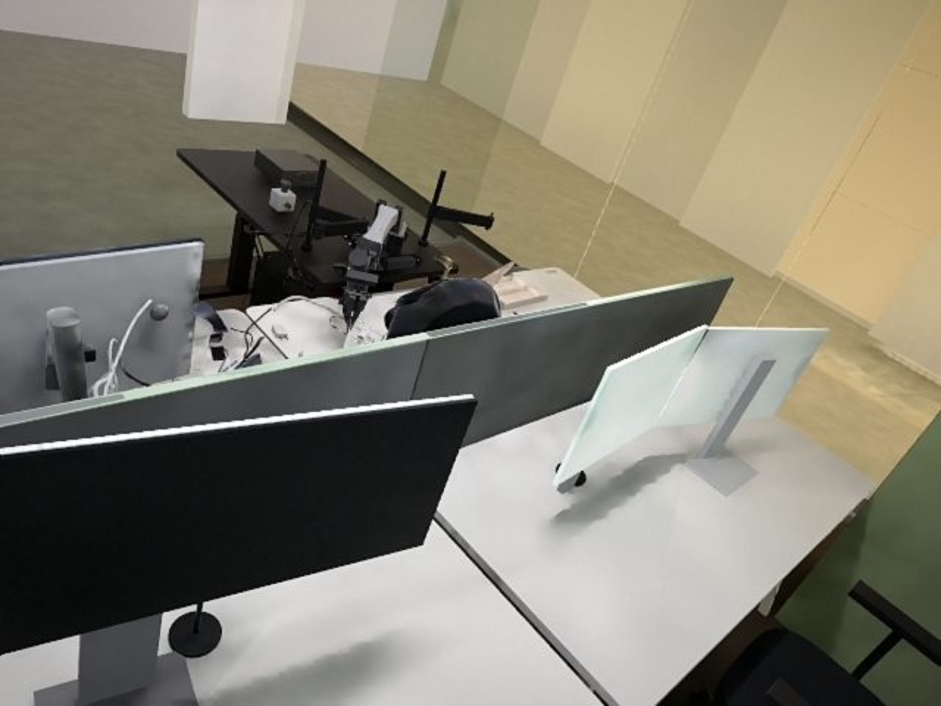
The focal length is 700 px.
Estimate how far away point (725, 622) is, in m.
1.664
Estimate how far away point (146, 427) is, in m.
1.165
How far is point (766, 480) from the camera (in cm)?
225.8
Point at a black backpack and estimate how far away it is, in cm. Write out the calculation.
Position in the image: (444, 294)
Endpoints: (385, 315), (496, 293)
Size in the image = sqrt((496 - 385)**2 + (315 - 293)**2) = 113 px
True size ~ 28.7 cm
Distance = focal length * true size / size in the image = 700 * 28.7 / 113 = 177.8 cm
